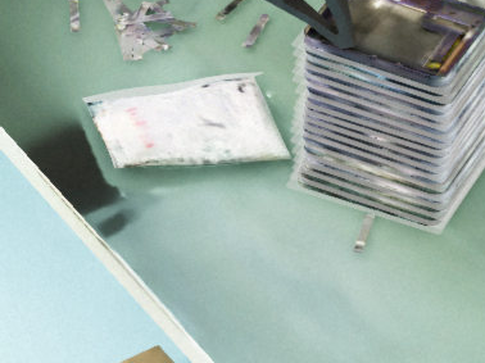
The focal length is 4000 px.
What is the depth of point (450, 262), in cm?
302.1
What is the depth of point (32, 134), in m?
3.12
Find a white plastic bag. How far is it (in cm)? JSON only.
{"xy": [200, 125], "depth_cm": 311.7}
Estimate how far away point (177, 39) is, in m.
3.22
